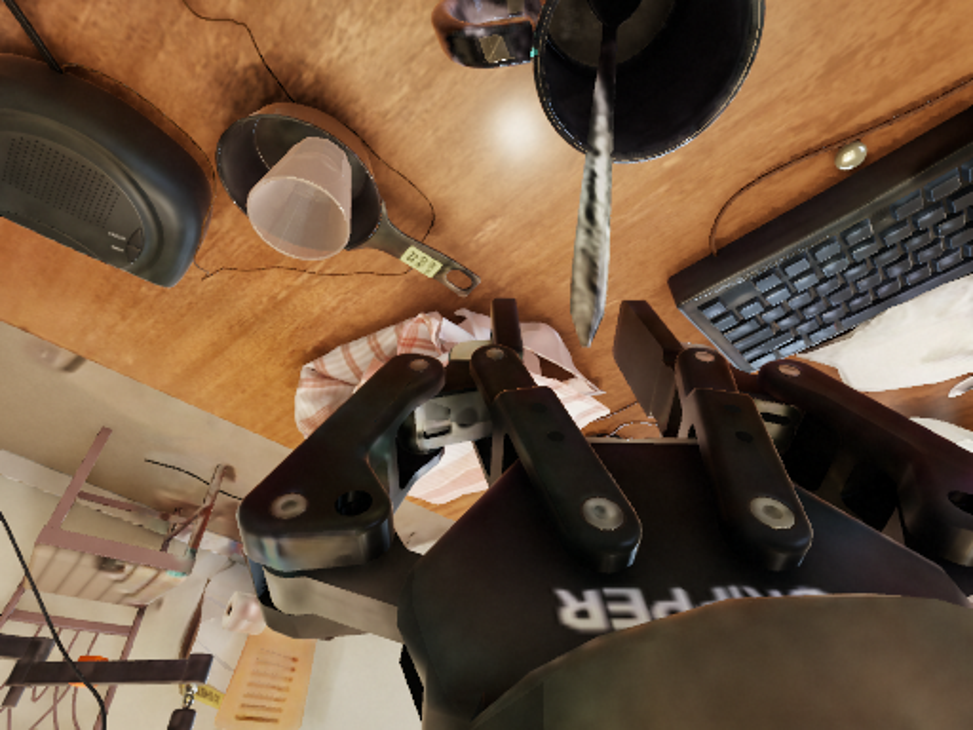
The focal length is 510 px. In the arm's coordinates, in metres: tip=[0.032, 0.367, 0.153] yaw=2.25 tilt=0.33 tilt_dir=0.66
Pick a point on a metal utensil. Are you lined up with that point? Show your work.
Metal utensil: at (599, 206)
Going straight down, the gripper lands at: (529, 99)
Gap right in the picture: about 0.022 m
Gap up in the picture: about 0.003 m
Picture right, in the arm's axes = (cos(yaw), sin(yaw)) = (cos(2.25), sin(2.25)) = (-0.628, 0.778)
Picture up, in the arm's axes = (-sin(yaw), cos(yaw)) = (-0.778, -0.628)
Move = gap right * picture right + gap up * picture up = 0.022 * (-0.628, 0.778) + 0.003 * (-0.778, -0.628) = (-0.016, 0.015) m
Target = tip + move = (0.032, 0.367) + (-0.016, 0.015) = (0.016, 0.382) m
Distance to move = sqrt((-0.016)^2 + 0.015^2) = 0.022 m
Lined up (within 0.02 m)? 0.022 >= 0.02, so no
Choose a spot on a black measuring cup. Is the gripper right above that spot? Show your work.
Black measuring cup: at (255, 156)
Going straight down, the gripper lands at: (529, 99)
Gap right in the picture: about -0.162 m
Gap up in the picture: about -0.036 m
Picture right, in the arm's axes = (cos(yaw), sin(yaw)) = (cos(2.25), sin(2.25)) = (-0.628, 0.778)
Picture up, in the arm's axes = (-sin(yaw), cos(yaw)) = (-0.778, -0.628)
Move = gap right * picture right + gap up * picture up = -0.162 * (-0.628, 0.778) + (-0.036) * (-0.778, -0.628) = (0.130, -0.103) m
Target = tip + move = (0.032, 0.367) + (0.130, -0.103) = (0.162, 0.264) m
Distance to move = sqrt(0.130^2 + (-0.103)^2) = 0.166 m
Lined up (within 0.02 m)? 0.166 >= 0.02, so no
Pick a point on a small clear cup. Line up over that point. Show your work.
Small clear cup: at (301, 196)
Going straight down, the gripper lands at: (529, 99)
Gap right in the picture: about -0.136 m
Gap up in the picture: about -0.054 m
Picture right, in the arm's axes = (cos(yaw), sin(yaw)) = (cos(2.25), sin(2.25)) = (-0.628, 0.778)
Picture up, in the arm's axes = (-sin(yaw), cos(yaw)) = (-0.778, -0.628)
Move = gap right * picture right + gap up * picture up = -0.136 * (-0.628, 0.778) + (-0.054) * (-0.778, -0.628) = (0.127, -0.072) m
Target = tip + move = (0.032, 0.367) + (0.127, -0.072) = (0.159, 0.295) m
Distance to move = sqrt(0.127^2 + (-0.072)^2) = 0.146 m
Lined up before moving (within 0.02 m)? 0.146 >= 0.02, so no
